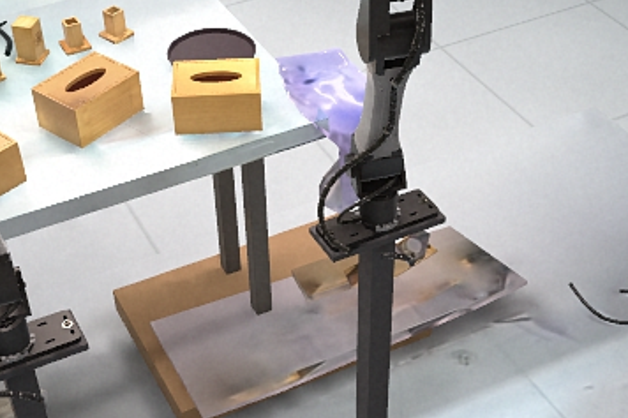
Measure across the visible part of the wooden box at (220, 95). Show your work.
True span: about 16.0 cm
Edge pixels: (171, 98), (261, 94)
Span in pixels = sqrt((261 - 171)^2 + (98 - 94)^2) = 90 px
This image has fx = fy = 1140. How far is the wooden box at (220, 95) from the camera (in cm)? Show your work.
Depth = focal length * true span / span in pixels = 1140 * 16.0 / 90 = 202.7 cm
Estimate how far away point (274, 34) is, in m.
3.825
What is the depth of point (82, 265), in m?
2.991
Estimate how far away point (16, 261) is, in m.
3.010
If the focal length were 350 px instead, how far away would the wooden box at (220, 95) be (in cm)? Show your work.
Depth = focal length * true span / span in pixels = 350 * 16.0 / 90 = 62.2 cm
